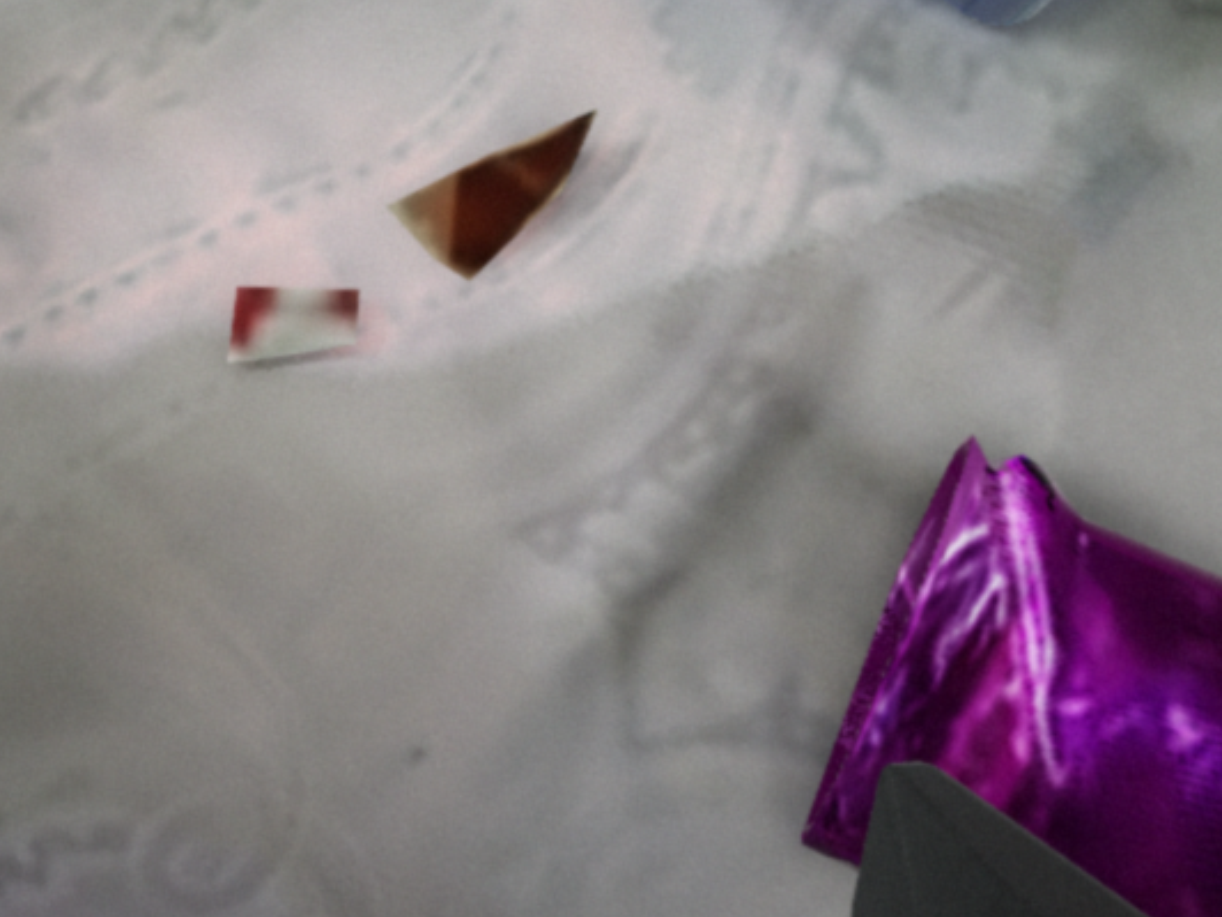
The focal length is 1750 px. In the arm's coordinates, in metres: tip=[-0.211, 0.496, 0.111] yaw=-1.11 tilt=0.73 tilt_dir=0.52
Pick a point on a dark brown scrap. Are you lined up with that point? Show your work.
Dark brown scrap: at (439, 214)
Going straight down, the gripper lands at: (360, 789)
Offset right in the picture ≈ 0.012 m
Offset up in the picture ≈ 0.080 m
Picture right, in the arm's axes = (cos(yaw), sin(yaw)) = (cos(-1.11), sin(-1.11)) = (0.445, -0.896)
Picture up, in the arm's axes = (-sin(yaw), cos(yaw)) = (0.896, 0.445)
Move = offset right × picture right + offset up × picture up = 0.012 × (0.445, -0.896) + 0.080 × (0.896, 0.445) = (0.077, 0.025) m
Target = tip + move = (-0.211, 0.496) + (0.077, 0.025) = (-0.134, 0.521) m
Length of the move = √(0.077² + 0.025²) = 0.081 m
Lined up (within 0.02 m)? 0.081 ≥ 0.02, so no
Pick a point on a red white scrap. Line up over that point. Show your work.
Red white scrap: at (263, 311)
Going straight down, the gripper lands at: (360, 789)
Offset right in the picture ≈ -0.013 m
Offset up in the picture ≈ 0.066 m
Picture right, in the arm's axes = (cos(yaw), sin(yaw)) = (cos(-1.11), sin(-1.11)) = (0.445, -0.896)
Picture up, in the arm's axes = (-sin(yaw), cos(yaw)) = (0.896, 0.445)
Move = offset right × picture right + offset up × picture up = -0.013 × (0.445, -0.896) + 0.066 × (0.896, 0.445) = (0.053, 0.041) m
Target = tip + move = (-0.211, 0.496) + (0.053, 0.041) = (-0.158, 0.537) m
Length of the move = √(0.053² + 0.041²) = 0.067 m
Lined up before moving (within 0.02 m)? 0.067 ≥ 0.02, so no
